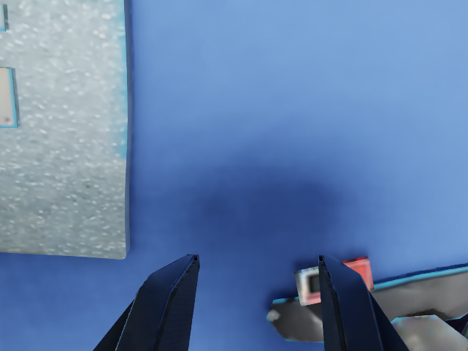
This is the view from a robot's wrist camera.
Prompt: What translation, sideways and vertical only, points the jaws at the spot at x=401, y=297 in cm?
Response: Right: 5.5 centimetres; down: 4.7 centimetres.

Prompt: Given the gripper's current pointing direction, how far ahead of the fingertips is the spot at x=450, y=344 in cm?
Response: Roughly 2.5 centimetres.

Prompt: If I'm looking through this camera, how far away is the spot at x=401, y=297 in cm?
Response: Roughly 19.1 centimetres.

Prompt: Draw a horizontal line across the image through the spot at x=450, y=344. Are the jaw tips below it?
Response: No.

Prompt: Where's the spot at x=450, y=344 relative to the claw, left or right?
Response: Right.

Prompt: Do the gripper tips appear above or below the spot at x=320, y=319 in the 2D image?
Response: Above.

